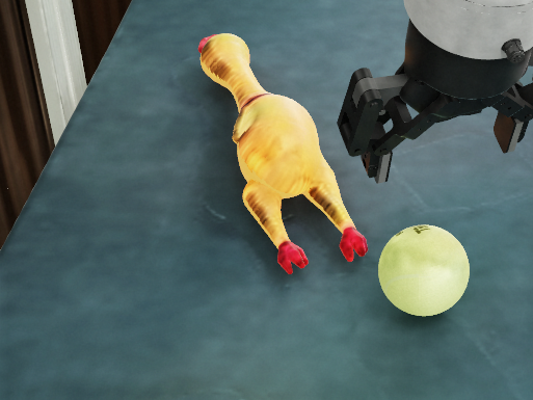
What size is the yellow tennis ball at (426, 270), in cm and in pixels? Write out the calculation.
Actual size ≈ 6.6 cm
Opposite edges: (378, 270), (469, 270)
Size in the image = 469 - 378 = 91 px
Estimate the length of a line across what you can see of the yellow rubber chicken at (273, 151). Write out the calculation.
Actual size ≈ 7.0 cm
Opposite edges: (240, 166), (316, 132)
Size in the image = √((316 - 240)² + (166 - 132)²) = 83 px
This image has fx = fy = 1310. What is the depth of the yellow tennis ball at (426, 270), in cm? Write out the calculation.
Distance = focal length · actual size / size in the image = 1310 · 6.6 / 91 = 95.0 cm
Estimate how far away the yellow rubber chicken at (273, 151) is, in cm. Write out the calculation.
Distance = focal length · actual size / size in the image = 1310 · 7.0 / 83 = 110.5 cm
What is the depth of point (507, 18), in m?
0.699
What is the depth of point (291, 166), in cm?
104.4
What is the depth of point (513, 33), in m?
0.712
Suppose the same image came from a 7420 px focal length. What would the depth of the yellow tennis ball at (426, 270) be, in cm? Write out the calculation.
Distance = focal length · actual size / size in the image = 7420 · 6.6 / 91 = 538.2 cm
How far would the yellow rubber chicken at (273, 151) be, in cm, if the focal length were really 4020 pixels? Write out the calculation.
Distance = focal length · actual size / size in the image = 4020 · 7.0 / 83 = 339.0 cm
